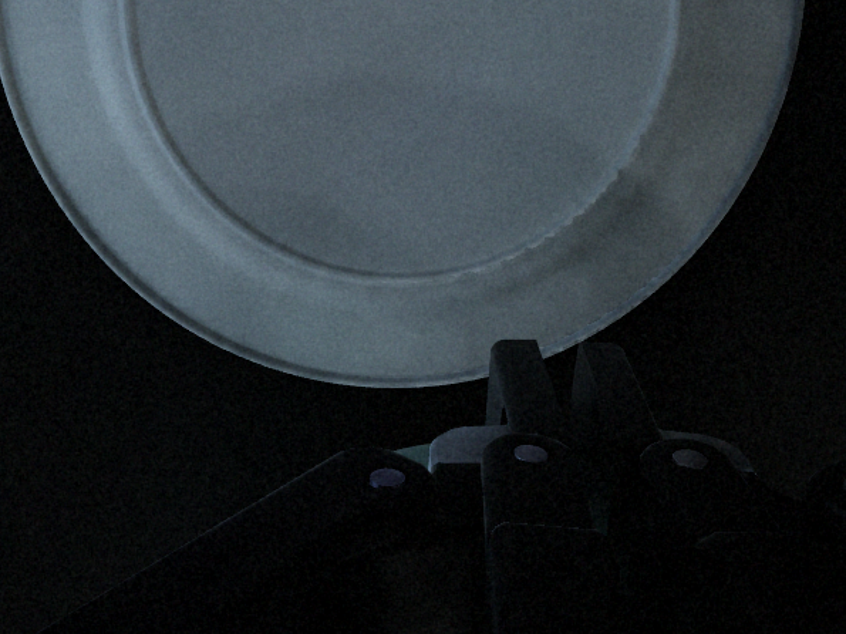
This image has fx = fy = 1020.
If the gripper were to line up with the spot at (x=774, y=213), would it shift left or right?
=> Right!
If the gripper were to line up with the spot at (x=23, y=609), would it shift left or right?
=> Left!
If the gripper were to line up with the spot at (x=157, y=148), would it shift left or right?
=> Left!
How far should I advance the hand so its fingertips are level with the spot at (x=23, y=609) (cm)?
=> 9.1 centimeters from the fingertips.
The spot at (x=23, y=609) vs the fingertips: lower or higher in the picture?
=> In the picture, the spot at (x=23, y=609) appears lower than the fingertips.
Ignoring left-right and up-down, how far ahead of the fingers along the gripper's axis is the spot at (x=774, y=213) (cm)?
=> That'd be 9.9 centimeters.
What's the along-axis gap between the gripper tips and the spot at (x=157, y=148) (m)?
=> 0.083 meters forward.
